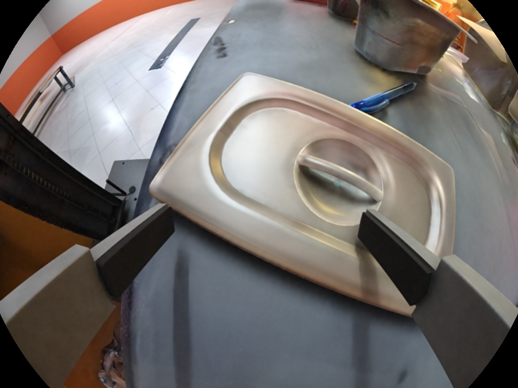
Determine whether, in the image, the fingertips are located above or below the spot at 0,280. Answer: above
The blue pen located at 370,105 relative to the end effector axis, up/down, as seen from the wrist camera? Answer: up: 0.064 metres
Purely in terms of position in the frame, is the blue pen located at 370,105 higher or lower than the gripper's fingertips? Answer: higher
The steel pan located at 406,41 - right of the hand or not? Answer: yes
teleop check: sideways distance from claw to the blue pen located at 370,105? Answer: right: 0.080 metres
